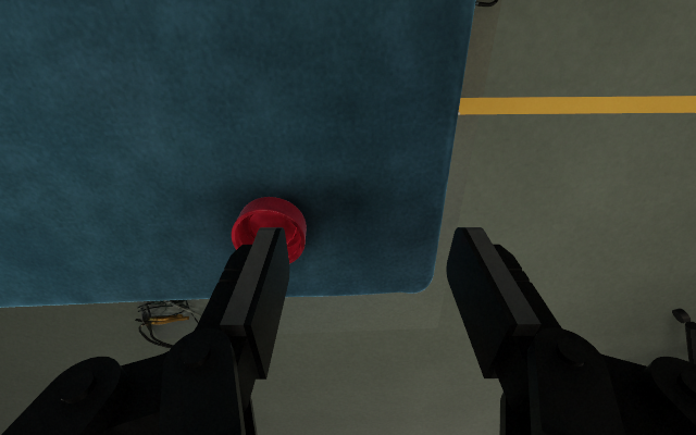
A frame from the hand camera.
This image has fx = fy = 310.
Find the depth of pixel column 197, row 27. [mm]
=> 104 mm
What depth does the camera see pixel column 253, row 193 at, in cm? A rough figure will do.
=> 14 cm
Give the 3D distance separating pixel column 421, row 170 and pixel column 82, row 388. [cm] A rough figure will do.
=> 12 cm
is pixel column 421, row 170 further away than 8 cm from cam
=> yes
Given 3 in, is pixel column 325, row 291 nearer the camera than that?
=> no
